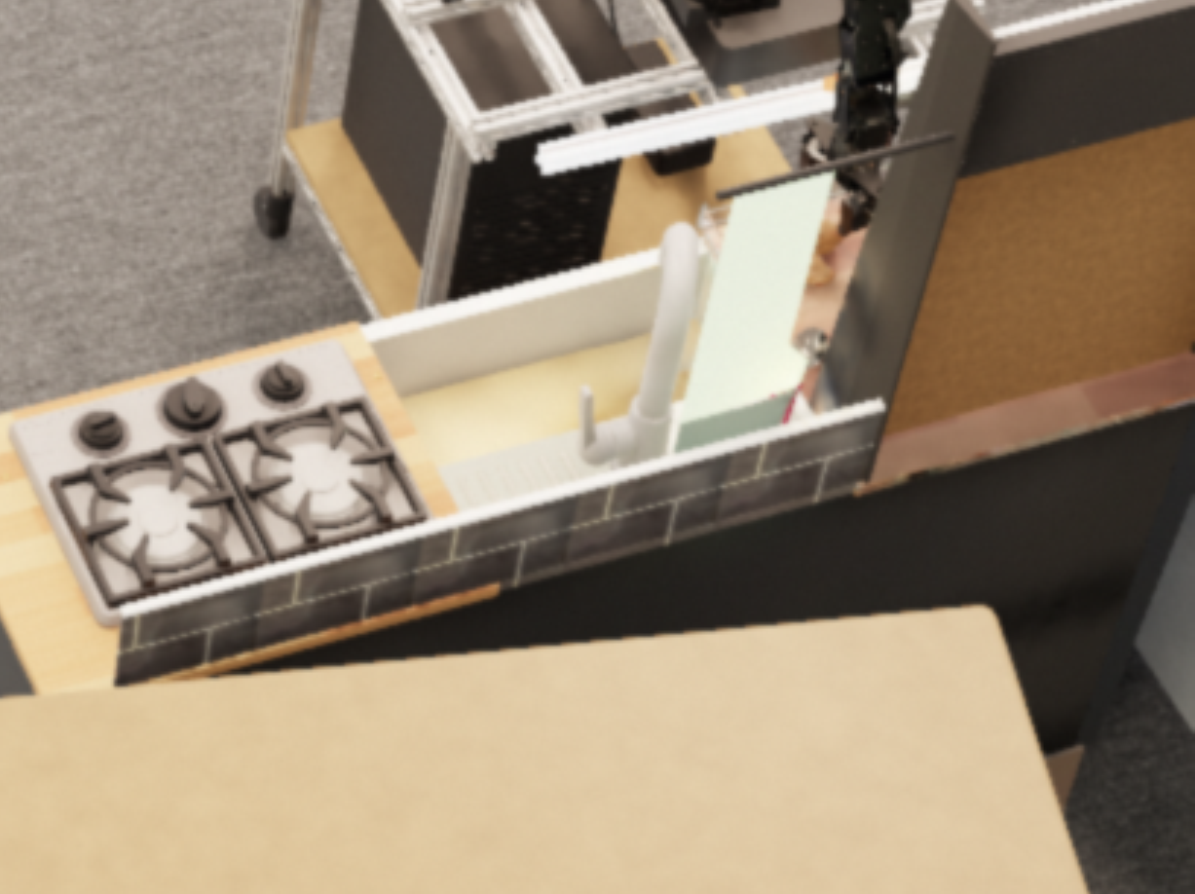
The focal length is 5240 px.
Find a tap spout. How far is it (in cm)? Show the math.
Location: (685, 243)
Opposite edges: (655, 420), (684, 222)
Span in the image = sqrt((684 - 655)^2 + (420 - 222)^2) = 200 px
Actual span ≈ 16.7 cm
Depth = focal length * actual span / span in the image = 5240 * 16.7 / 200 = 437.5 cm
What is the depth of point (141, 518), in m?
4.130
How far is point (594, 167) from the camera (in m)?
4.680
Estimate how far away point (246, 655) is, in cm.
407.9
